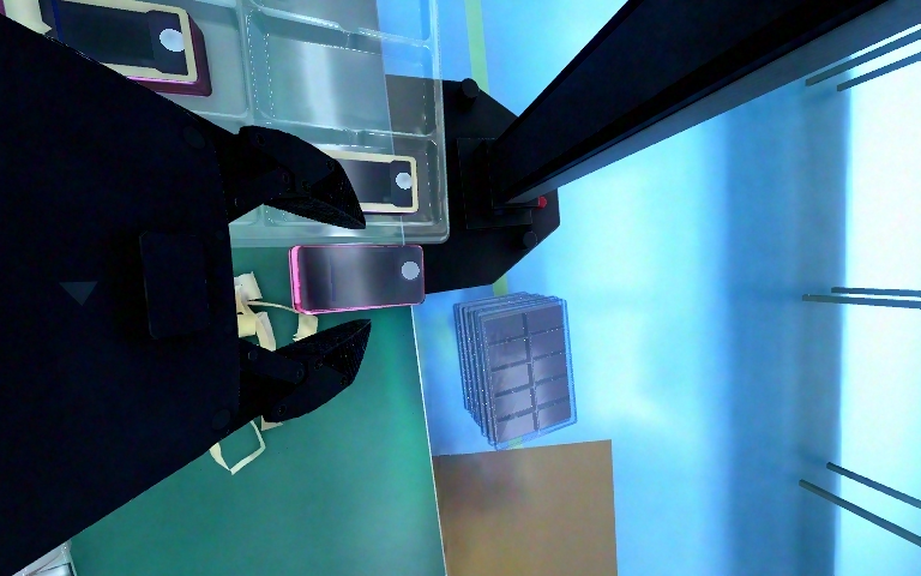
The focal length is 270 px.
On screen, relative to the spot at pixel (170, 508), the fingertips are higher.
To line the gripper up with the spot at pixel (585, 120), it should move 0.223 meters right and 0.219 meters up.
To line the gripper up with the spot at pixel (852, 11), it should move 0.335 meters right and 0.180 meters up.
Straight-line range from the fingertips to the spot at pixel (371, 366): 0.117 meters.
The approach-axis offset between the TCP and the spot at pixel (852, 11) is 0.041 meters.
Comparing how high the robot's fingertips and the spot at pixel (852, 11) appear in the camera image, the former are lower.
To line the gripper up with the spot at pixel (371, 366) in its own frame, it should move 0.029 meters left and 0.094 meters down.
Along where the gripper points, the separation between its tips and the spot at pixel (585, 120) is 0.239 meters.
